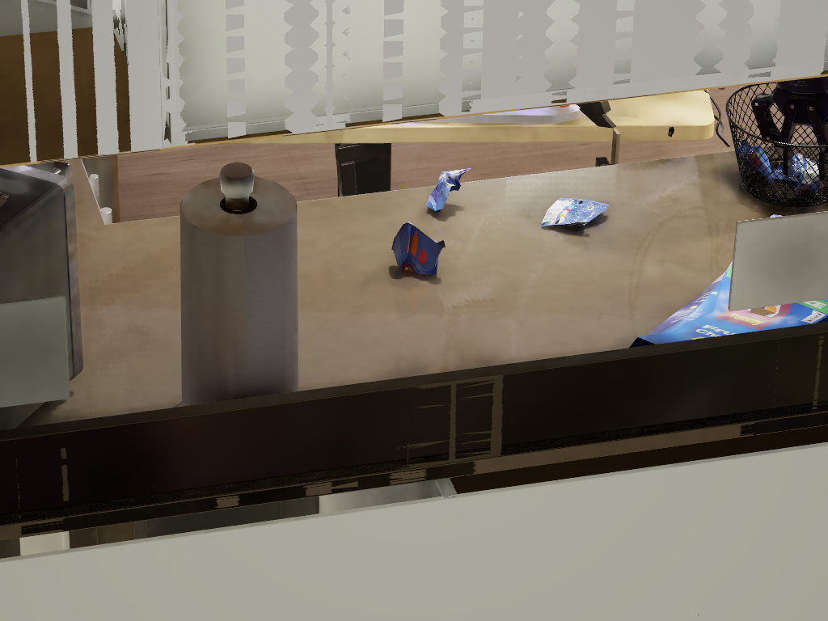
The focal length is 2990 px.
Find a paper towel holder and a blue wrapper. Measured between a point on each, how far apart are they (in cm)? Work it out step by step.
Paper towel holder: at (230, 185), depth: about 317.2 cm
Blue wrapper: at (438, 193), depth: about 379.0 cm
Offset across the image: about 22.6 cm
Depth offset = 379.0 - 317.2 = 61.8 cm
Total distance = sqrt(offset across the image^2 + depth offset^2) = sqrt(22.6^2 + 61.8^2) = 65.8 cm
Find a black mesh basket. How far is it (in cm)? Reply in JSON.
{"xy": [760, 193], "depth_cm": 384.9}
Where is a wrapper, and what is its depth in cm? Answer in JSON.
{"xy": [407, 242], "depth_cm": 365.1}
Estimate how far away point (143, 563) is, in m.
3.261
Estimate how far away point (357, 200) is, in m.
3.828
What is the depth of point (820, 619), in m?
3.563
